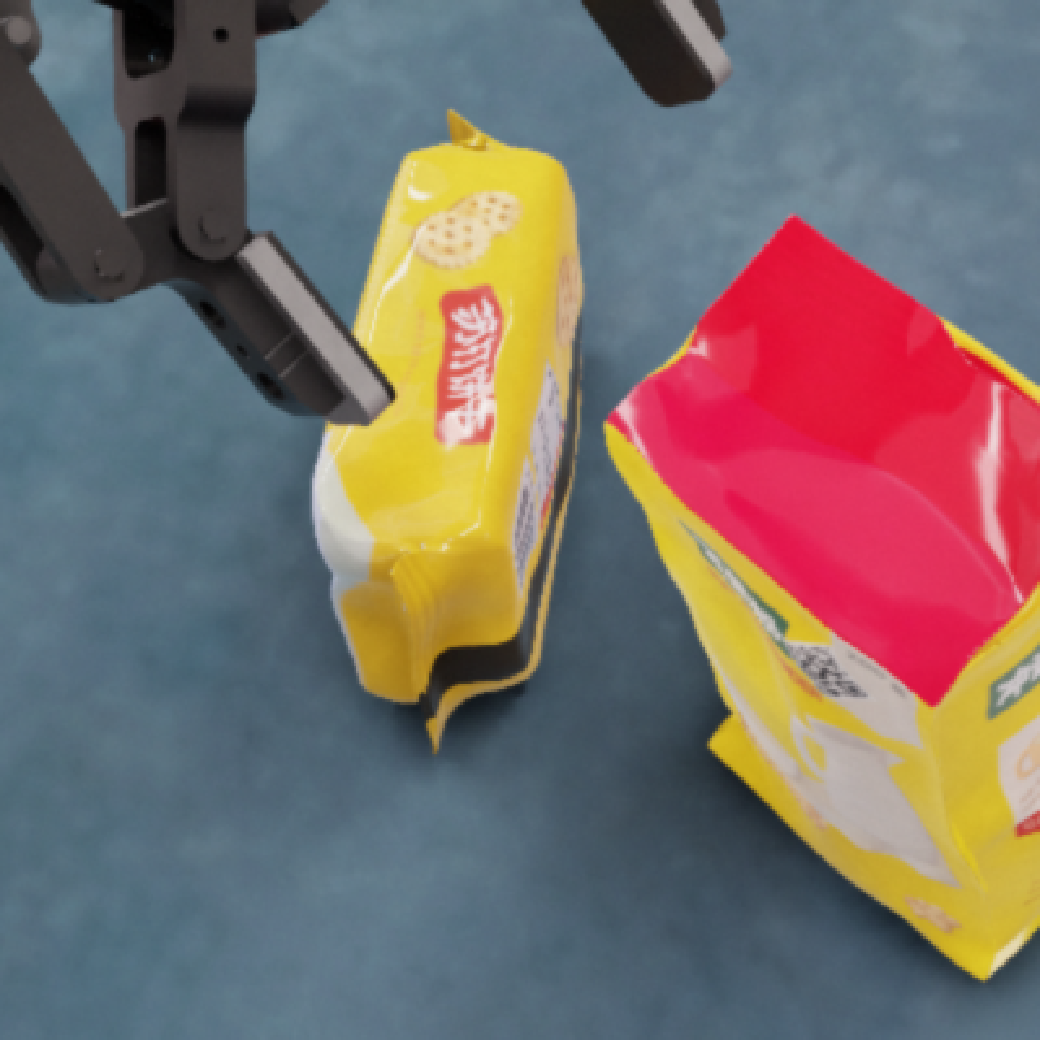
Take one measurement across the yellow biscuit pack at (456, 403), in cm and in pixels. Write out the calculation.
Actual size ≈ 15.0 cm
Opposite edges: (401, 701), (504, 146)
Size in pixels = √((504 - 401)² + (701 - 146)²) = 564 px
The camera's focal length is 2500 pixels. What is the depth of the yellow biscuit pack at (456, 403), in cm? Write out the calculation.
Distance from the camera = focal length · actual size / size in pixels = 2500 · 15.0 / 564 = 66.5 cm
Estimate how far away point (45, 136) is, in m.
0.394
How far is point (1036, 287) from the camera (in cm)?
73.8
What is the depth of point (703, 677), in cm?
67.1
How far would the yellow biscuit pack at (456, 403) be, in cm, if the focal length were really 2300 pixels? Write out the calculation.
Distance from the camera = focal length · actual size / size in pixels = 2300 · 15.0 / 564 = 61.2 cm
